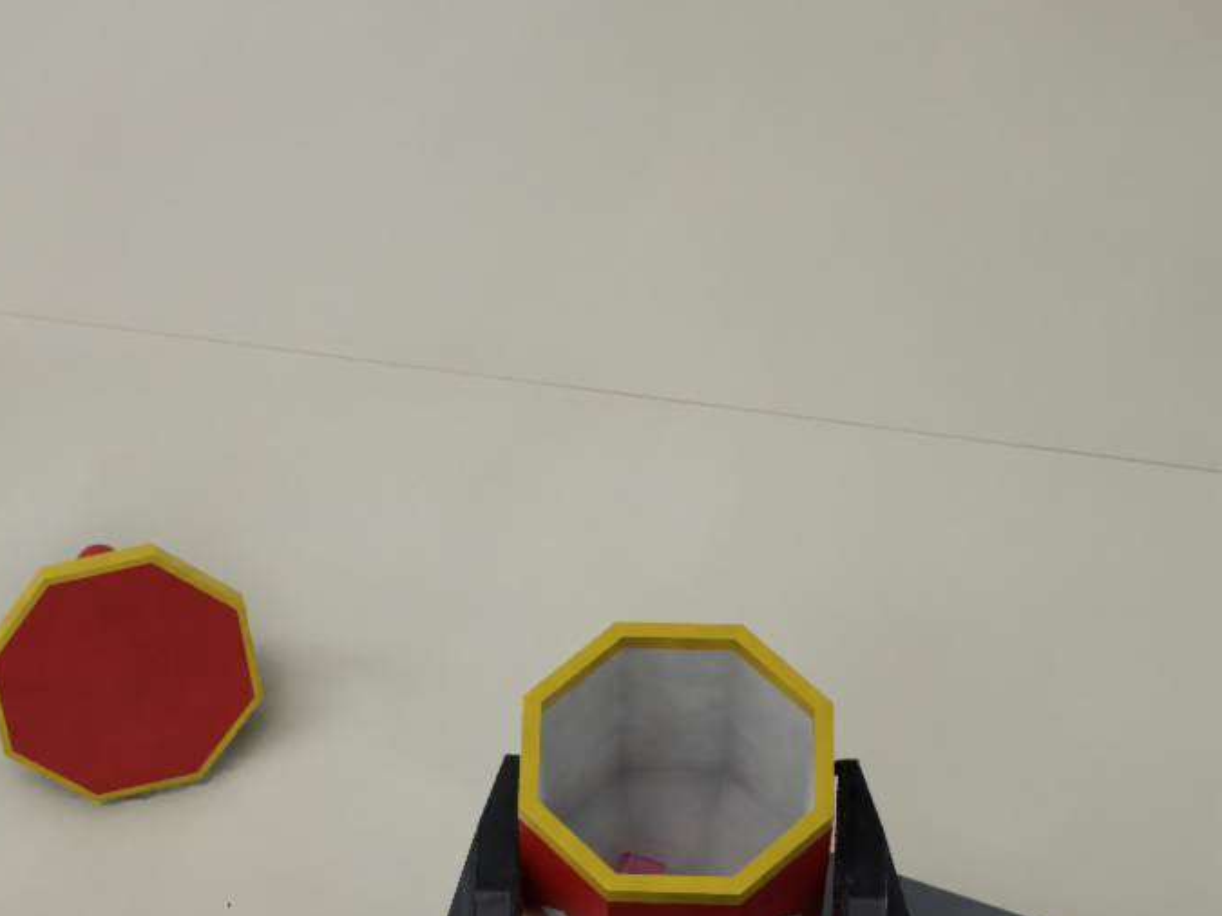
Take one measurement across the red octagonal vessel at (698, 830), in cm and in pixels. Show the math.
Actual size ≈ 5.4 cm
Endpoints: (519, 826), (832, 833)
Size in the image = √((832 - 519)² + (833 - 826)²) = 313 px
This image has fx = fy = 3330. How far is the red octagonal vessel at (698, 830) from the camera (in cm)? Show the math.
Distance = focal length × actual size / size in the image = 3330 × 5.4 / 313 = 57.5 cm
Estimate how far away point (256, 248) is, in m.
0.881
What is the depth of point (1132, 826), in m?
0.766
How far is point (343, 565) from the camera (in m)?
0.823
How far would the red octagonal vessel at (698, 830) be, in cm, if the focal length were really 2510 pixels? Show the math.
Distance = focal length × actual size / size in the image = 2510 × 5.4 / 313 = 43.3 cm
